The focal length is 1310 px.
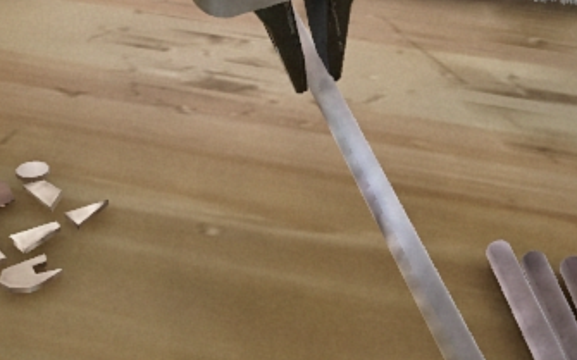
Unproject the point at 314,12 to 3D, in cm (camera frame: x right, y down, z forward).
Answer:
(0.7, -4.4, 34.7)

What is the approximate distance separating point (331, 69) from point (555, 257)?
0.079m

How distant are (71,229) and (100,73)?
9.9cm

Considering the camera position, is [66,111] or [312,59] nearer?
[312,59]

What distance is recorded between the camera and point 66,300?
13.25 inches

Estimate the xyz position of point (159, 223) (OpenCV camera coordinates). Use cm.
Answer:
(-3.7, 1.2, 36.9)

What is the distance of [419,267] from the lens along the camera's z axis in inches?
10.94

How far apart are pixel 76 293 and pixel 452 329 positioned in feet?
0.387

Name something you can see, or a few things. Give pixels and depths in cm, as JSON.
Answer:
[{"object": "glue sticks", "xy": [541, 309], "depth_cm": 33.0}, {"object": "long thin rod", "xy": [410, 252], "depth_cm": 28.3}]

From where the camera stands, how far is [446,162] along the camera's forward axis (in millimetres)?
399

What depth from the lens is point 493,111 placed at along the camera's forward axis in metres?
0.429

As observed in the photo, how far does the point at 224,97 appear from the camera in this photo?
0.435m

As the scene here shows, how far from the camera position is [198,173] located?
39.2 centimetres

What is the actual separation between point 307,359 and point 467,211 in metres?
0.082

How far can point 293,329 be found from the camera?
0.327m

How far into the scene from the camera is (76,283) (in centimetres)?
34.3

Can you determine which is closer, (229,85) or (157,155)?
(157,155)

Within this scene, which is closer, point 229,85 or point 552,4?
point 229,85
